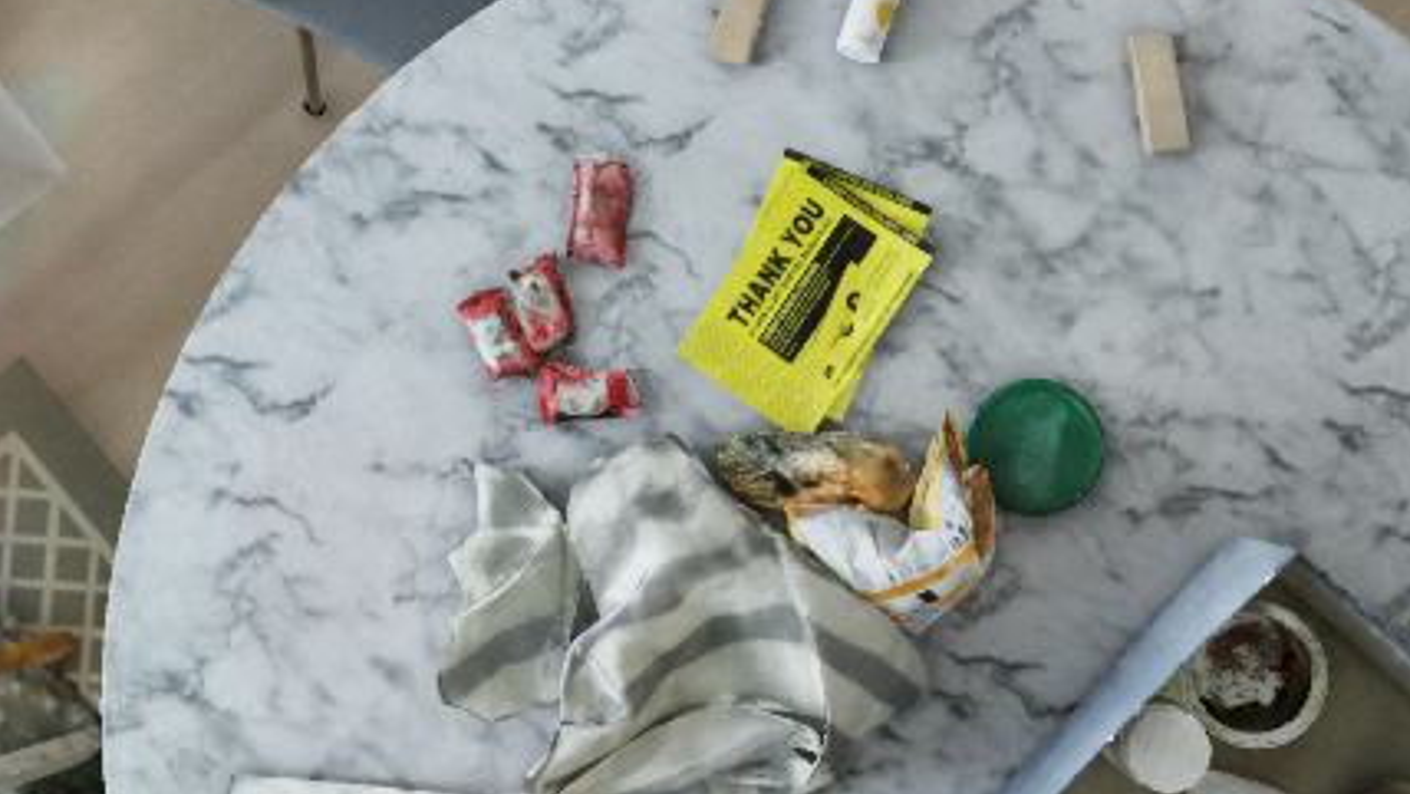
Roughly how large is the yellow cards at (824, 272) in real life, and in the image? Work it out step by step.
Physical size: about 15.0 cm
Opposite edges: (739, 398), (871, 204)
Apparent size = sqrt((871 - 739)^2 + (398 - 204)^2) = 235 px
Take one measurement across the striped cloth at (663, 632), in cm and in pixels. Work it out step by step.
Physical size: about 27.0 cm
Opposite edges: (448, 648), (888, 617)
Apparent size = sqrt((888 - 448)^2 + (648 - 617)^2) = 441 px
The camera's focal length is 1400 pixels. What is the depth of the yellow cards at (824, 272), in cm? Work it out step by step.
Distance = focal length * physical size / apparent size = 1400 * 15.0 / 235 = 89.4 cm
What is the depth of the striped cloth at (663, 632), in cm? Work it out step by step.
Distance = focal length * physical size / apparent size = 1400 * 27.0 / 441 = 85.7 cm
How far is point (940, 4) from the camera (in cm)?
90.7
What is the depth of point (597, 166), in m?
0.904
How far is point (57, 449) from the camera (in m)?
1.677
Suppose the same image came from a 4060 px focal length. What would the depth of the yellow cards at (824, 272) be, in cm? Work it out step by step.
Distance = focal length * physical size / apparent size = 4060 * 15.0 / 235 = 259.1 cm
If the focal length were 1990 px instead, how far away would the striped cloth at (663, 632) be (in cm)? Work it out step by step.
Distance = focal length * physical size / apparent size = 1990 * 27.0 / 441 = 121.8 cm
